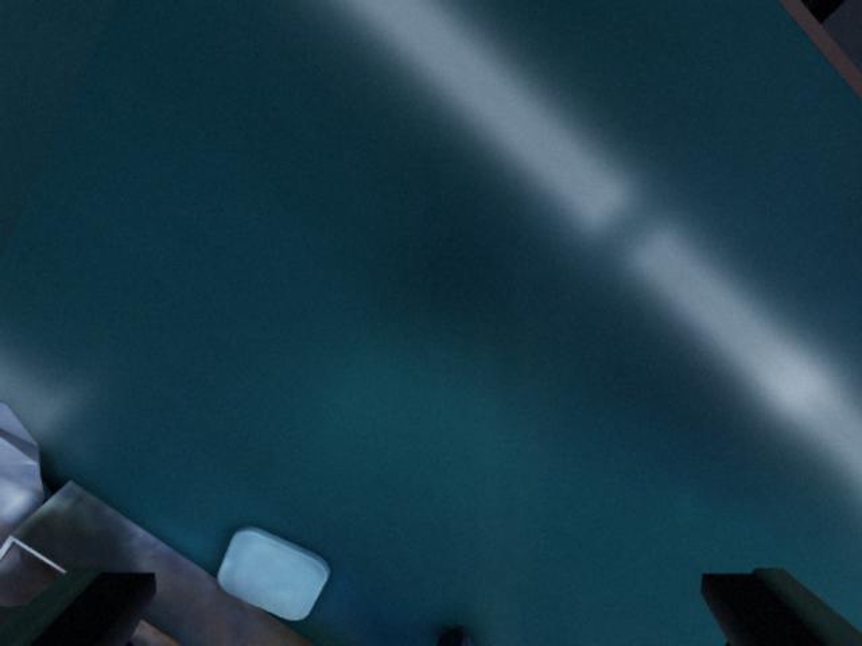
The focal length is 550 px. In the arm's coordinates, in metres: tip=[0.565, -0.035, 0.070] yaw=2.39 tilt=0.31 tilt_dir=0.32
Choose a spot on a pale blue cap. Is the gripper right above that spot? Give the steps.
Pale blue cap: pixel (271, 583)
Going straight down, the gripper lands at: (488, 261)
Gap right in the image: about -0.128 m
Gap up in the image: about -0.222 m
Image right, in the arm's axes = (cos(yaw), sin(yaw)) = (cos(2.39), sin(2.39)) = (-0.731, 0.683)
Image up, in the arm's axes = (-sin(yaw), cos(yaw)) = (-0.683, -0.731)
Move = gap right * image right + gap up * image up = -0.128 * (-0.731, 0.683) + (-0.222) * (-0.683, -0.731) = (0.245, 0.075) m
New position = tip + move = (0.565, -0.035) + (0.245, 0.075) = (0.810, 0.040) m
Distance to move = sqrt(0.245^2 + 0.075^2) = 0.256 m
Lined up (within 0.02 m)? 0.256 >= 0.02, so no
